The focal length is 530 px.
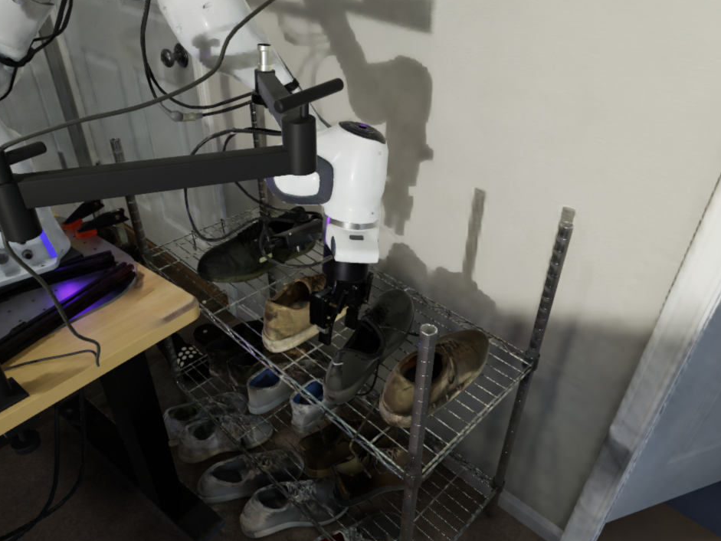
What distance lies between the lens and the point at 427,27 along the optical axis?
40.01 inches

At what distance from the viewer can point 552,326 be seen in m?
1.090

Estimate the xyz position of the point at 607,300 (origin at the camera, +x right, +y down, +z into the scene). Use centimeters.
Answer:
(45.4, 5.4, 98.3)

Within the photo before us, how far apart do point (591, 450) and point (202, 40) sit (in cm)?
108.4

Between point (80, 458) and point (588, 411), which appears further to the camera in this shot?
point (80, 458)

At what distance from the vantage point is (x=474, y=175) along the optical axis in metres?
1.077

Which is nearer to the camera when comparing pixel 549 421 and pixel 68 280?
pixel 68 280

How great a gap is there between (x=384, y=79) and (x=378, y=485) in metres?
0.929

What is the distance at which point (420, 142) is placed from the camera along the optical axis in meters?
1.138

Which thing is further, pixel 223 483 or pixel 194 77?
pixel 194 77

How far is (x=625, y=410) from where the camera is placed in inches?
40.71

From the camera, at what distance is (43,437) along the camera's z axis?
1.586 m

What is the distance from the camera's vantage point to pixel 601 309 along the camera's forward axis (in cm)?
99.9

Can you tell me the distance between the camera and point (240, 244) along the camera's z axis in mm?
1256

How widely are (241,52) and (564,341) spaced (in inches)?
31.75

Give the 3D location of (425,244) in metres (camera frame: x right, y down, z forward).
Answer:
(0.152, -0.062, 1.247)

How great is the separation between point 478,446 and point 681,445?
18.92 inches
